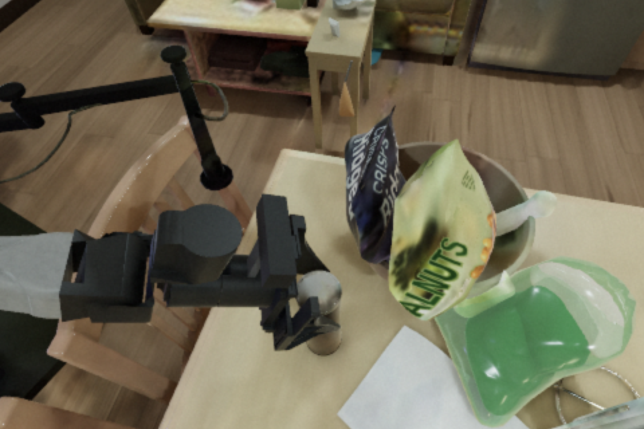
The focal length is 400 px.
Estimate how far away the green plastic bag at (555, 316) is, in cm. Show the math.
True span ~ 23.9 cm
Edges: (459, 374), (619, 279)
Apparent span = sqrt((619 - 459)**2 + (374 - 279)**2) = 186 px
Distance from the camera = focal length * true span / apparent span = 400 * 23.9 / 186 = 51.4 cm
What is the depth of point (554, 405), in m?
0.56
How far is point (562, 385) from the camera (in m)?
0.57
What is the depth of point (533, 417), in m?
0.55
